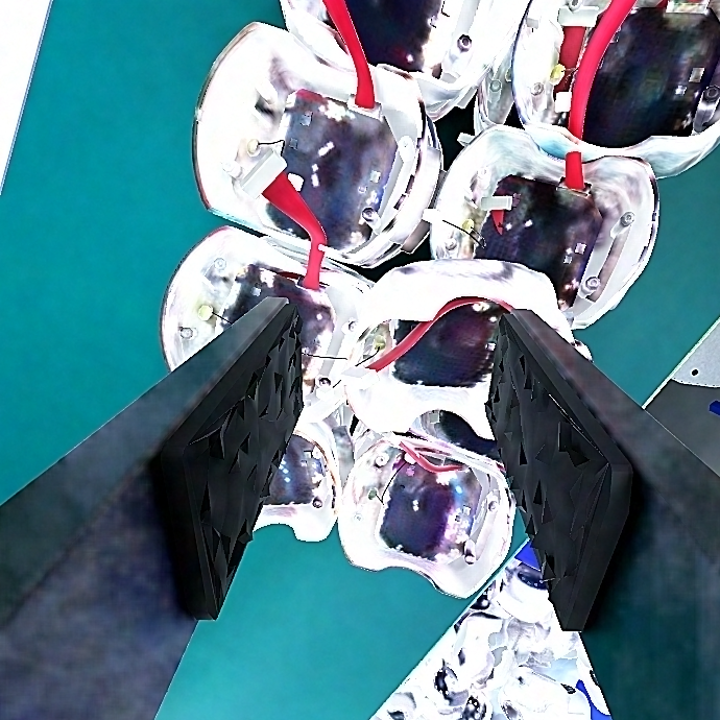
(1) Teleop check — nudging the hand 0.2 m forward, would it still be short of the spot at [440, 90]? Yes or no?
Solution: No
(2) What's the camera depth reading for the white housing located at [398, 478], in m?
Solution: 0.251
(3) Robot, how far up or down in your own frame do you need to shift to line up with the white housing located at [398, 478], in m? Use signs: + is up.
Solution: -0.115
